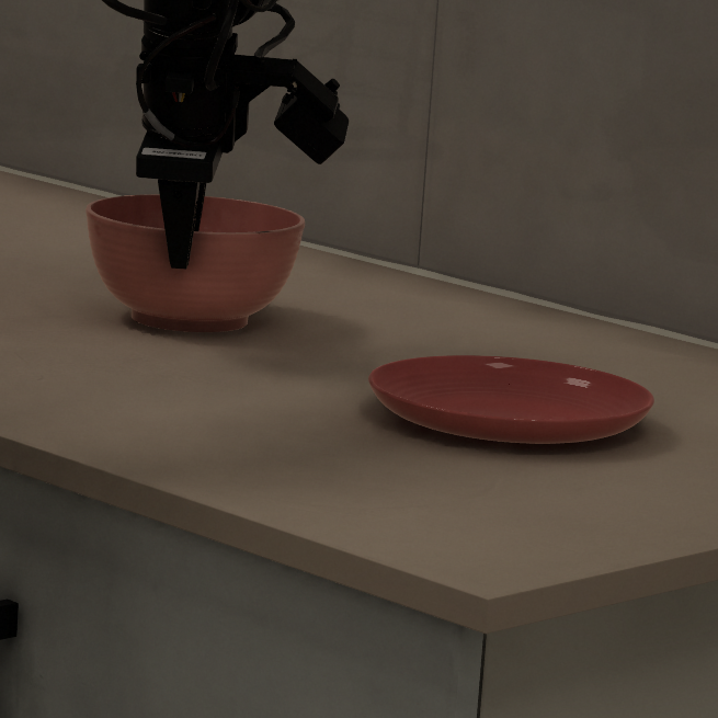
> Please tell me the depth of the pink plate at pixel (x=440, y=399) as seen from the camera.
The pink plate at pixel (x=440, y=399) has a depth from the camera of 2.09 m.
> Please tell me the depth of the surface at (x=152, y=129) as seen from the camera.
The surface at (x=152, y=129) has a depth from the camera of 2.15 m.
> Please tell me the depth of the surface at (x=392, y=400) as seen from the camera.
The surface at (x=392, y=400) has a depth from the camera of 2.01 m.
> Please tell me the depth of the surface at (x=357, y=48) as seen from the camera.
The surface at (x=357, y=48) has a depth from the camera of 2.55 m.
> Please tell me the depth of the surface at (x=235, y=412) as seen from the camera.
The surface at (x=235, y=412) has a depth from the camera of 2.04 m.
> Please tell me the depth of the pink bowl at pixel (x=232, y=270) as seen from the camera.
The pink bowl at pixel (x=232, y=270) has a depth from the camera of 2.22 m.
> Tell me the distance between the pink plate at pixel (x=440, y=399) and the pink bowl at pixel (x=232, y=270).
The real-world distance between the pink plate at pixel (x=440, y=399) and the pink bowl at pixel (x=232, y=270) is approximately 0.21 m.
> Is the surface at (x=363, y=262) in front of the surface at (x=172, y=104), as seen from the camera?
No.
